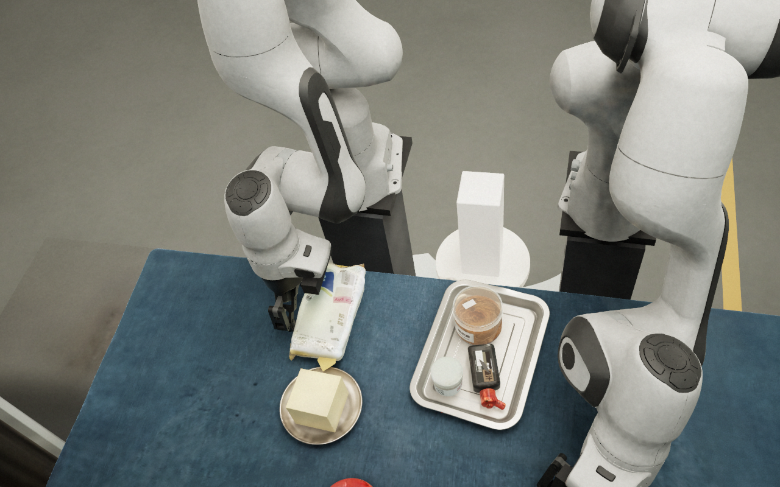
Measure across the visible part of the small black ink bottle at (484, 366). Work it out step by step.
Actual span ≈ 7.6 cm
Edges: (481, 344), (487, 388)
Apparent span = √((487 − 481)² + (388 − 344)²) = 44 px
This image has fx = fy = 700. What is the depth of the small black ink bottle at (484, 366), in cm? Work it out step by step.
Distance = focal length × actual span ÷ apparent span = 700 × 7.6 ÷ 44 = 120.9 cm
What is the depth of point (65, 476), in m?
1.146
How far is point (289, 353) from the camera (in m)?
1.232
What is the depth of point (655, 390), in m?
0.724
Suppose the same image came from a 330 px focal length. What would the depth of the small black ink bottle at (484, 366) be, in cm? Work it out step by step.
Distance = focal length × actual span ÷ apparent span = 330 × 7.6 ÷ 44 = 57.0 cm
